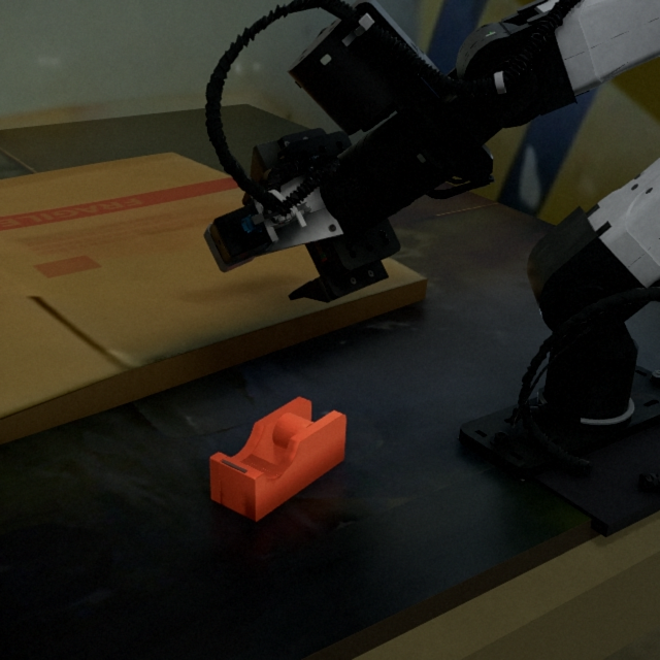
The 3D distance between the spot at pixel 100,258 and the spot at pixel 627,256 comes to 48.5 cm.
The depth of the spot at pixel 609,207 is 68.4 cm.
From the viewpoint of this photo, the spot at pixel 210,260 is 93.8 cm away.
Along the optical axis, the spot at pixel 100,258 lies beyond the spot at pixel 627,256 by 25.7 cm.
Looking through the camera, the spot at pixel 102,254 is about 92.9 cm away.
The camera is separated from the spot at pixel 284,204 by 64.6 cm.
Along the camera's viewing axis, the spot at pixel 553,63 is 61.5 cm out.
